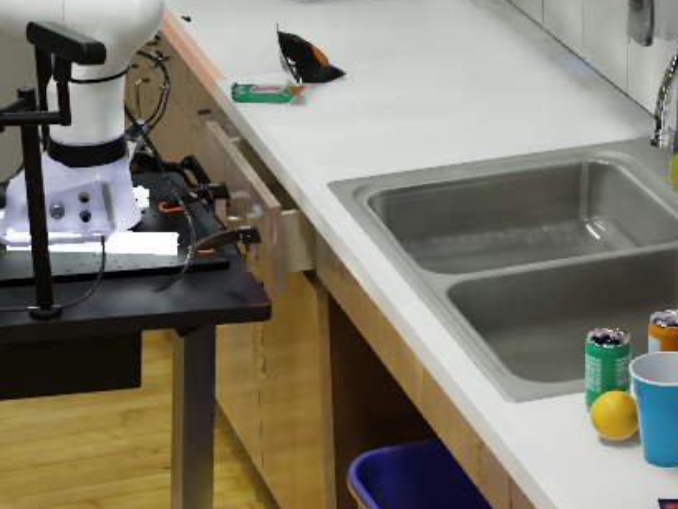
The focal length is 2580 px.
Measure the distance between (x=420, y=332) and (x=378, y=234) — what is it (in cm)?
34.8

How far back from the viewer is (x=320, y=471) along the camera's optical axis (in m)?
4.288

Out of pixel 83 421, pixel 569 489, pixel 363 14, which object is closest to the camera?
pixel 569 489

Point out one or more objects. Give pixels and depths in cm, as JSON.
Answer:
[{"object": "black crumpled pack", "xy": [302, 58], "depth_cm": 445.7}, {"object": "blue cup", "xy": [668, 413], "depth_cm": 306.9}]

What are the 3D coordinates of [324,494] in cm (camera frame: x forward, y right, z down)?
(428.9, -2.5, 40.0)

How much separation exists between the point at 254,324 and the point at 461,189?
0.414 meters

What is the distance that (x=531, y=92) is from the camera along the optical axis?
4.389m

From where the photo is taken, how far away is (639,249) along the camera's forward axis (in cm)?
374.5

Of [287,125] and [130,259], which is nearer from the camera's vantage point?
[130,259]

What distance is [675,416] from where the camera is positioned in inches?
120.93

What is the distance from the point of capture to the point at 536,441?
10.448ft

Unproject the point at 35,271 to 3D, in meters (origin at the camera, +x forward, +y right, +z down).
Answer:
(3.553, -0.419, 0.023)

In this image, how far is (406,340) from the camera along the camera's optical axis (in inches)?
139.84

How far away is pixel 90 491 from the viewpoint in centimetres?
494.8

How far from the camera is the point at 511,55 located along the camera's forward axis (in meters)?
4.572

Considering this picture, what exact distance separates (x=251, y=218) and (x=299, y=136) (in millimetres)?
157

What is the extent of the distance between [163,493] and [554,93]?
1154 mm
